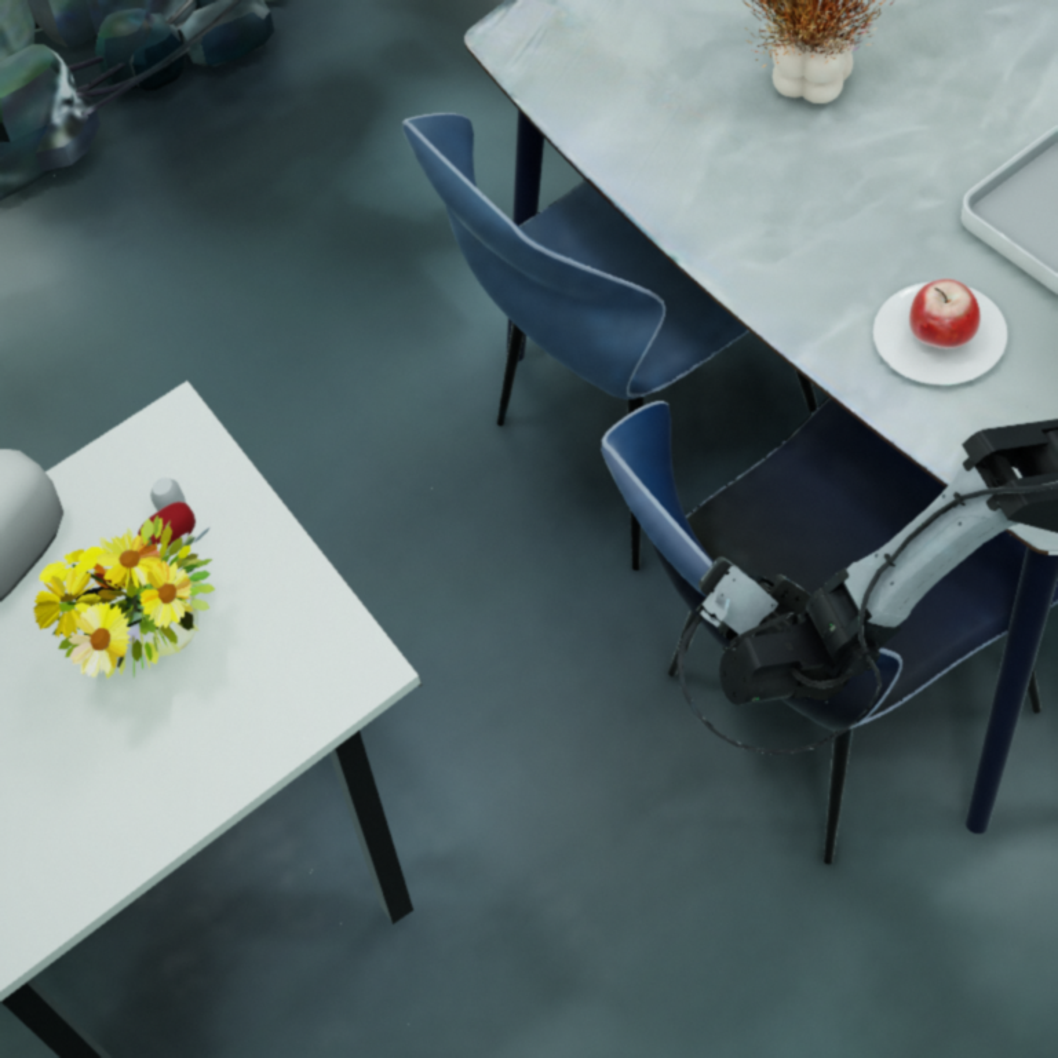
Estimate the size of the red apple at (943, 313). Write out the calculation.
Physical span ≈ 8.2 cm
Endpoints: (909, 313), (980, 313)
Span in pixels = 980 - 909 = 71 px
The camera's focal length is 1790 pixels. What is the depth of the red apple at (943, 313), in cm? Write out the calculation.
Distance from the camera = focal length · physical span / span in pixels = 1790 · 8.2 / 71 = 206.7 cm
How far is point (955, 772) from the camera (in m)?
2.63
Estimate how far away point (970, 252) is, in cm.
222.6
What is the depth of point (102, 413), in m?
3.18
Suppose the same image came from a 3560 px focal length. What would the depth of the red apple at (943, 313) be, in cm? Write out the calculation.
Distance from the camera = focal length · physical span / span in pixels = 3560 · 8.2 / 71 = 411.2 cm
